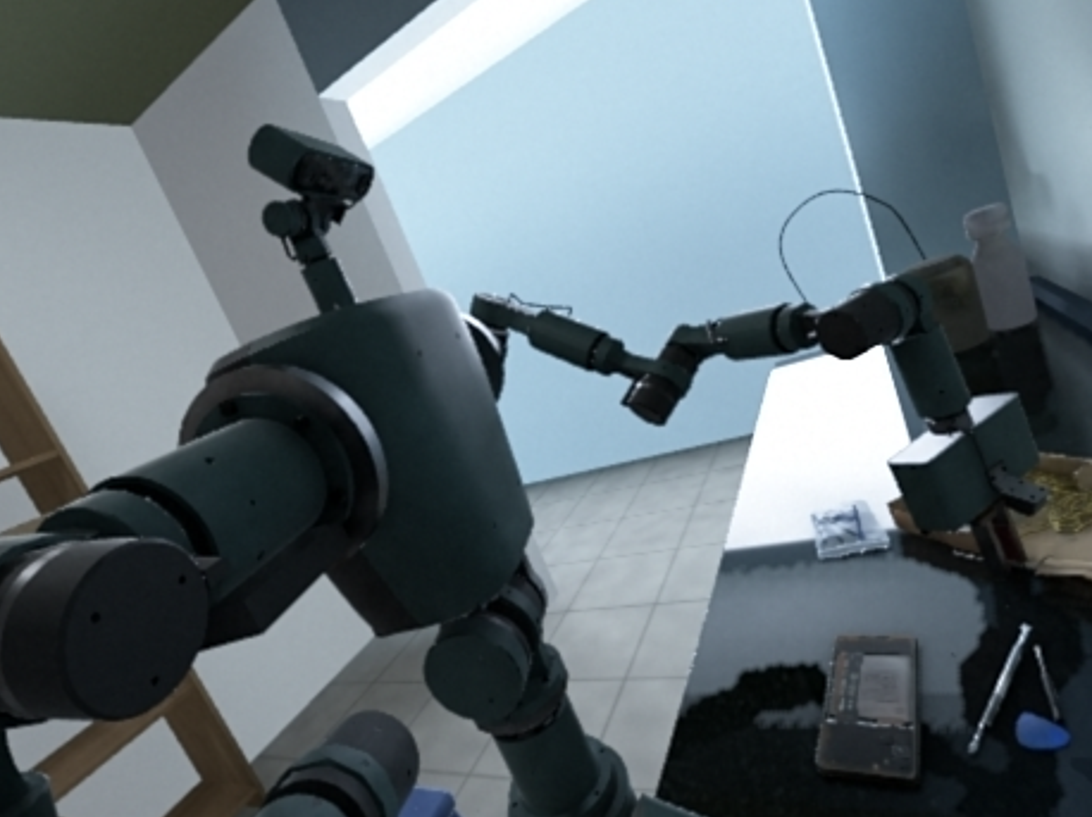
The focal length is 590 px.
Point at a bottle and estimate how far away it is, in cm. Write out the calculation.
Pixel: (1012, 310)
Edges: (983, 207), (1015, 326)
Size in the image = √((1015 − 983)² + (326 − 207)²) = 123 px
Physical size ≈ 24.8 cm
Depth = focal length × physical size ÷ size in the image = 590 × 24.8 ÷ 123 = 119.0 cm
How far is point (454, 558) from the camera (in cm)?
53.0
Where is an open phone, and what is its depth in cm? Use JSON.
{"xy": [852, 744], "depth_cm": 47.6}
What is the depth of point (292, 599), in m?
0.373
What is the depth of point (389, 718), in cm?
31.9
